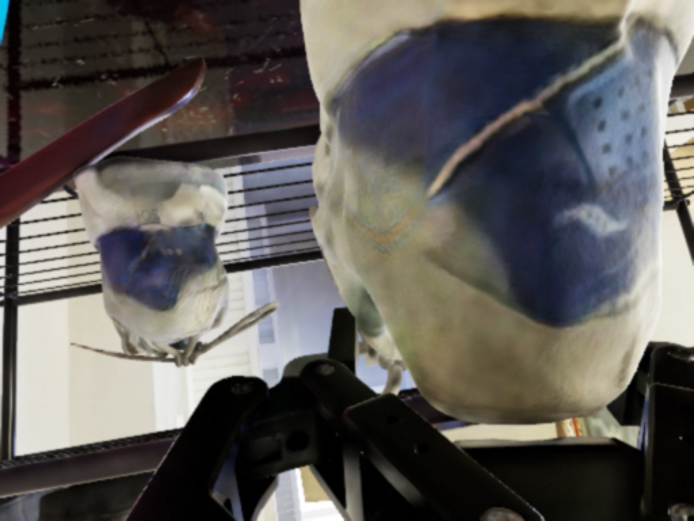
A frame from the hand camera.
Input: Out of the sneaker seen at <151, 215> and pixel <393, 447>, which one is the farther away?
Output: The sneaker seen at <151, 215>
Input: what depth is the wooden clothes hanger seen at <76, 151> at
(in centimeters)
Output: 28.7 cm
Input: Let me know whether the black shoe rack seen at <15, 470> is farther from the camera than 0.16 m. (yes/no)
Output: Yes
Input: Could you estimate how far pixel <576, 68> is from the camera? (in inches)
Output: 2.9 in
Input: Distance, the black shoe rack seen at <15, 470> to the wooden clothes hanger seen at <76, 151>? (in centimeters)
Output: 17.4 cm
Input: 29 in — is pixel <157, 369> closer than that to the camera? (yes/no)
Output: No
